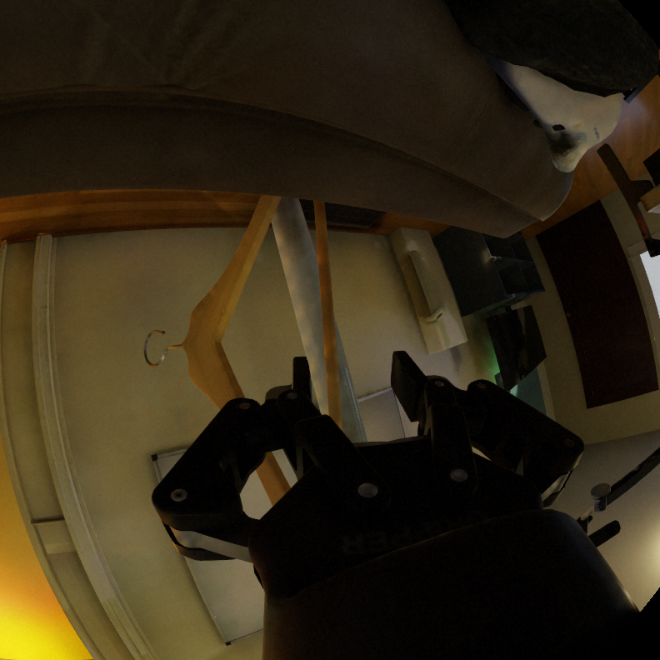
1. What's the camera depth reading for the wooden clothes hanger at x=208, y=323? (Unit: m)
0.267 metres
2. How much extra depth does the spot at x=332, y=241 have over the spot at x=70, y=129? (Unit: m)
1.649 metres
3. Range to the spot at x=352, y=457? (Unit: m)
0.081 metres
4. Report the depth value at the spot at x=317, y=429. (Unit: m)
0.093 metres
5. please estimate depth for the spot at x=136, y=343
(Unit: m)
1.014 metres
